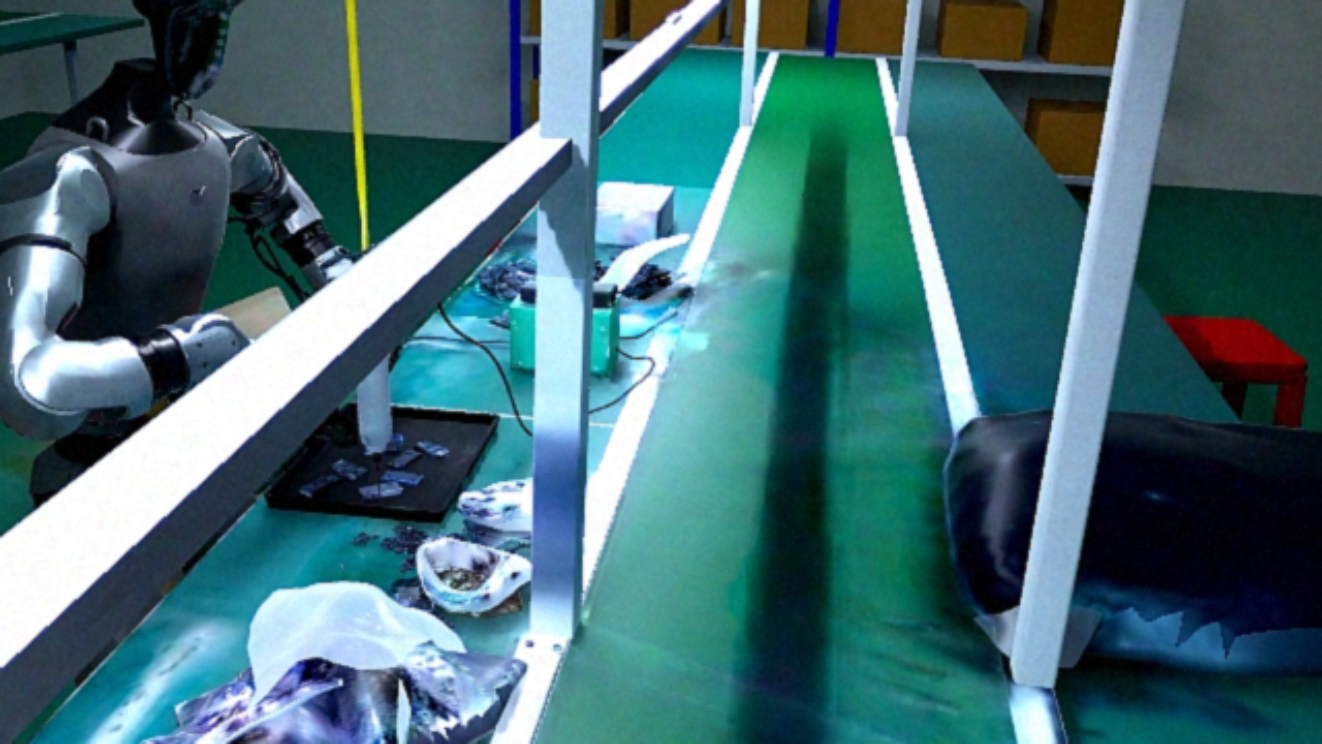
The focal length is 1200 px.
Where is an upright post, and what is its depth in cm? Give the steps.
Location: (558, 329)
Endpoints: (533, 460), (586, 462)
Span in pixels = √((586 - 533)² + (462 - 460)²) = 53 px
True span ≈ 4.4 cm
Distance = focal length · true span / span in pixels = 1200 · 4.4 / 53 = 99.6 cm
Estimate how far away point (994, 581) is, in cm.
109.3
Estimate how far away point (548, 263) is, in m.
0.923
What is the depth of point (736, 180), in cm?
269.5
